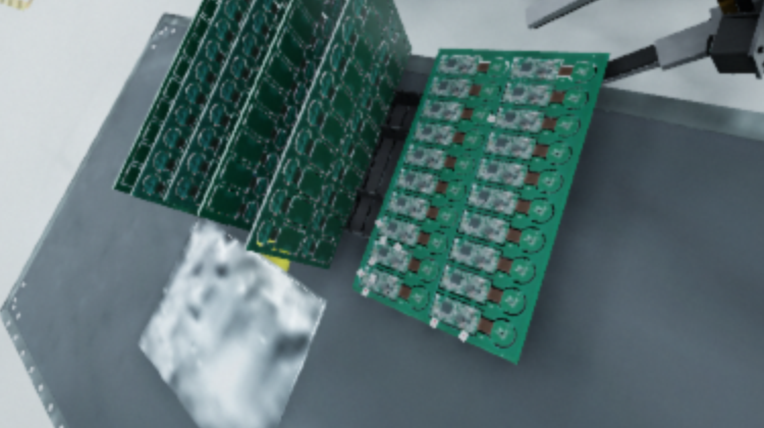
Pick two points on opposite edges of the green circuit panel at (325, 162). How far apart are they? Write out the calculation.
Physical size ≈ 21.8 cm
Edge pixels: (286, 258), (393, 0)
Apparent size = √((393 - 286)² + (258 - 0)²) = 279 px
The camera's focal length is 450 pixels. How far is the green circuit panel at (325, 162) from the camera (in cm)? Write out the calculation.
Distance = focal length · physical size / apparent size = 450 · 21.8 / 279 = 35.2 cm
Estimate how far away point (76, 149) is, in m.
1.163
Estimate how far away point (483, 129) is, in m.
0.345
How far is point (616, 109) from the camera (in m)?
0.332
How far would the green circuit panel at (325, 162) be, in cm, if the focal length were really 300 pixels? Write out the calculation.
Distance = focal length · physical size / apparent size = 300 · 21.8 / 279 = 23.4 cm
